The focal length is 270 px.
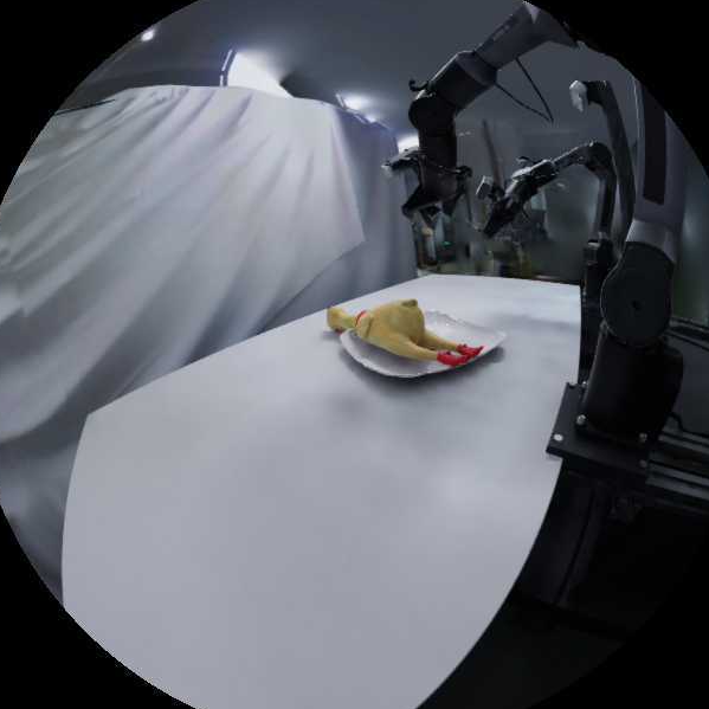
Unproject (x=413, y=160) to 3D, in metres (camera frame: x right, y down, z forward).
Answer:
(0.092, -0.307, 0.341)

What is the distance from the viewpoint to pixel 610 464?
0.14 m

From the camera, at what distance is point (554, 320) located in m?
0.48

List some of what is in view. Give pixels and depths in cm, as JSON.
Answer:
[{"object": "yellow rubber chicken", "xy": [386, 327], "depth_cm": 39.4}]

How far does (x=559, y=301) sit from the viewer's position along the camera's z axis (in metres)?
0.60

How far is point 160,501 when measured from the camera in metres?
0.20

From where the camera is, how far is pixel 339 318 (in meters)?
0.55

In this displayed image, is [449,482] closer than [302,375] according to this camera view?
Yes

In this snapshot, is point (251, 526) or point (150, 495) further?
point (150, 495)

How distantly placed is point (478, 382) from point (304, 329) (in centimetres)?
45.3

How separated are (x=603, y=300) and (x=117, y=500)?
503mm

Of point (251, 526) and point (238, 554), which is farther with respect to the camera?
point (251, 526)

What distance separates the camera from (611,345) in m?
0.15

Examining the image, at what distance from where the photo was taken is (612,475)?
5.48 inches

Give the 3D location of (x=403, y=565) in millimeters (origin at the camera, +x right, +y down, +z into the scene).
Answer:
(31, 137, 136)

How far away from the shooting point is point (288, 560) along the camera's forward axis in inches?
5.79

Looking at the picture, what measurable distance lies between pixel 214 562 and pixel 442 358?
334 millimetres

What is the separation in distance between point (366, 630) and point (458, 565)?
7.1cm
